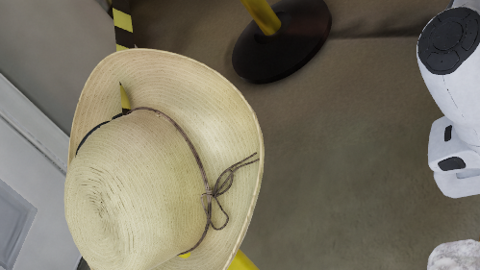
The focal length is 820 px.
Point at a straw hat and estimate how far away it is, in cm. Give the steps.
Position in the image: (112, 200)
Opposite edges: (67, 167), (255, 204)
Span in the image = sqrt((255 - 67)**2 + (204 - 167)**2) = 192 px
Actual span ~ 21.7 cm
Distance from the camera = focal length * actual span / span in the image = 820 * 21.7 / 192 = 92.7 cm
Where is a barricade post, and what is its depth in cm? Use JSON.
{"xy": [271, 41], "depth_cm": 250.3}
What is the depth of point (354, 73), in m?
2.303
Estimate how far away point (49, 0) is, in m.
2.535
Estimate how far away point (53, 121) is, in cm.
249.6
